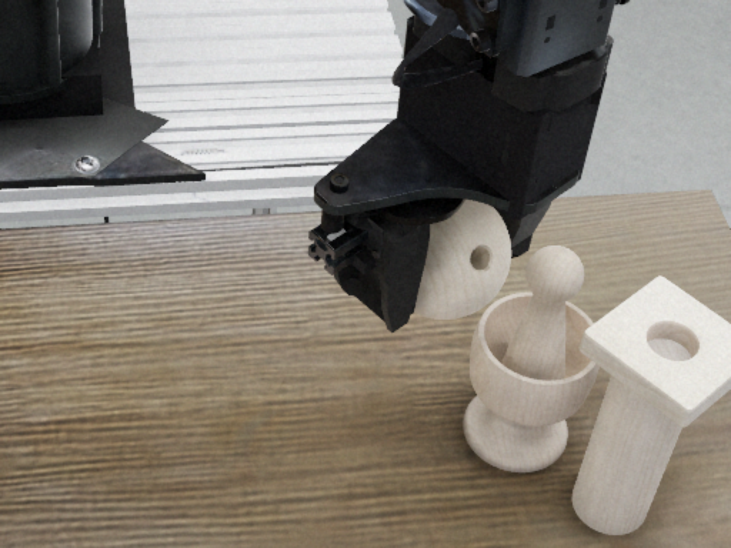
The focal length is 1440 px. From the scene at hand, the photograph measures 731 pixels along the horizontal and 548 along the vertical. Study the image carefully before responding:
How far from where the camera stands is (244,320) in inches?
23.62

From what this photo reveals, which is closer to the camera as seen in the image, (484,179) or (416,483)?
(484,179)

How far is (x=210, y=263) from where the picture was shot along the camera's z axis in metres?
0.62

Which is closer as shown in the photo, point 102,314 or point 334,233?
point 334,233

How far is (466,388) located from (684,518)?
0.10 m

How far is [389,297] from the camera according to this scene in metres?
0.41

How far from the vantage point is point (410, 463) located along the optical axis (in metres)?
0.56

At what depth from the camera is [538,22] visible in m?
0.33

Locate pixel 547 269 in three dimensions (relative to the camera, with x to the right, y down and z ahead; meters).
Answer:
(0.063, -0.002, 0.500)

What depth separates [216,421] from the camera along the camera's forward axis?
1.844 ft

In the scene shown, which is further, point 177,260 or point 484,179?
point 177,260

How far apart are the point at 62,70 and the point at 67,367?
0.16 m

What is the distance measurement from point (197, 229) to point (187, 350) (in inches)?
2.78

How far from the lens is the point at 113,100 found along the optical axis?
2.274 feet

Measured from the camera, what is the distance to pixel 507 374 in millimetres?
519

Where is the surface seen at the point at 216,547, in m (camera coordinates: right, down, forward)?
(-0.054, 0.099, 0.522)

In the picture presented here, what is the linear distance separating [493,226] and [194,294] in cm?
21.1
